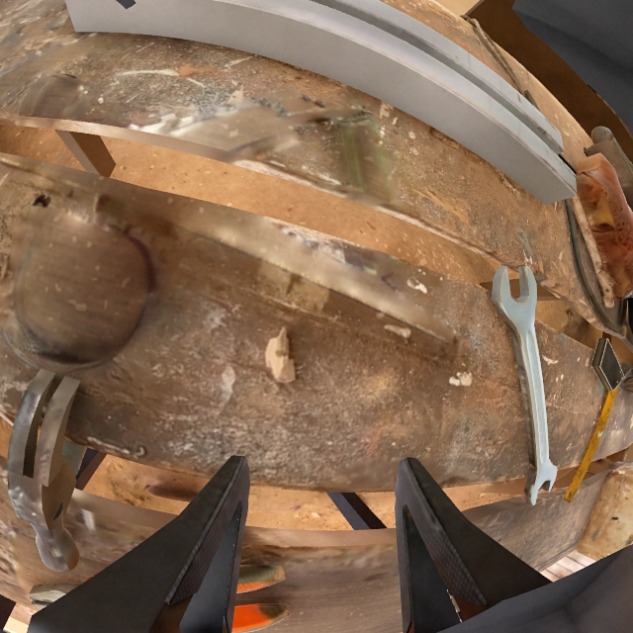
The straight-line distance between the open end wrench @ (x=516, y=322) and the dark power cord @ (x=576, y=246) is 15 cm.
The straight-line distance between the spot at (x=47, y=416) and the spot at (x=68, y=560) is 9 cm.
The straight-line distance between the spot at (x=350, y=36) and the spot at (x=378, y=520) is 77 cm.
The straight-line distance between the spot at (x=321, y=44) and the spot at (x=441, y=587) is 26 cm.
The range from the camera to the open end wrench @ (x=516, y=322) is 21 cm.
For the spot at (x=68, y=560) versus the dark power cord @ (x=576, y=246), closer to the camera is the spot at (x=68, y=560).
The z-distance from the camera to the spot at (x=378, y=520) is 59 cm.
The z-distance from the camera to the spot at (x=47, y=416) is 10 cm.
